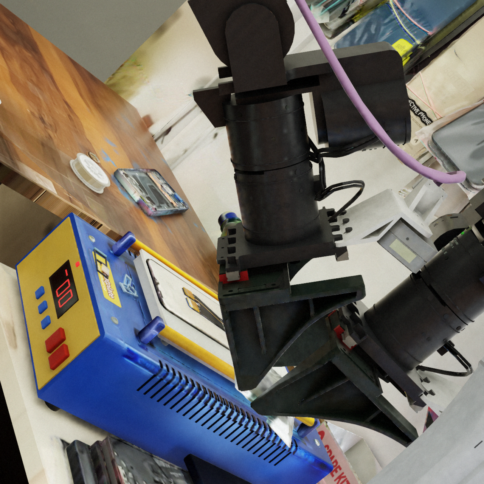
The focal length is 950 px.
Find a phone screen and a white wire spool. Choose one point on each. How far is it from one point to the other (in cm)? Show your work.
Phone screen: at (194, 301), depth ~ 89.5 cm
White wire spool: at (97, 175), depth ~ 106.5 cm
Offset in the image plane ~ 17.6 cm
Depth offset = 106.5 - 89.5 = 17.0 cm
Straight-line distance = sqrt(offset in the image plane**2 + depth offset**2) = sqrt(17.6**2 + 17.0**2) = 24.5 cm
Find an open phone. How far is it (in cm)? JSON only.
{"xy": [146, 188], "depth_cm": 120.6}
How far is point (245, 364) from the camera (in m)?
0.686
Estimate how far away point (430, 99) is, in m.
1.012
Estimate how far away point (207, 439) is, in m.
0.865
